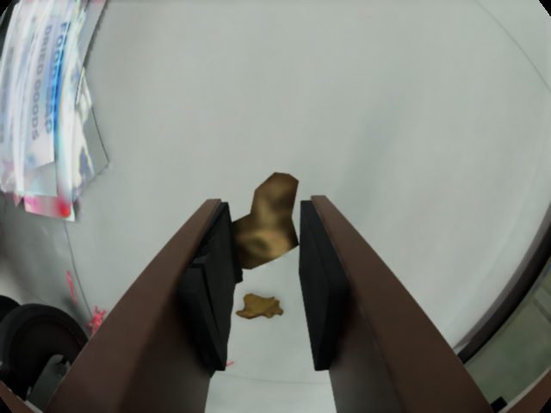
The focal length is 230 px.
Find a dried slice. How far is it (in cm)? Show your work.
Pixel: (277, 233)
Opposite edges: (264, 180), (266, 263)
Size in the image = √((266 − 264)² + (263 − 180)²) = 83 px
Real size ≈ 2.6 cm
Distance from the camera = focal length × real size ÷ size in the image = 230 × 2.6 ÷ 83 = 7.2 cm
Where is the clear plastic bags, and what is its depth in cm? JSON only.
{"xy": [65, 206], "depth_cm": 17.8}
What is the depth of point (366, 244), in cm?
3.8
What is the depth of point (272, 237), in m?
0.071
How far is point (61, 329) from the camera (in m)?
0.209
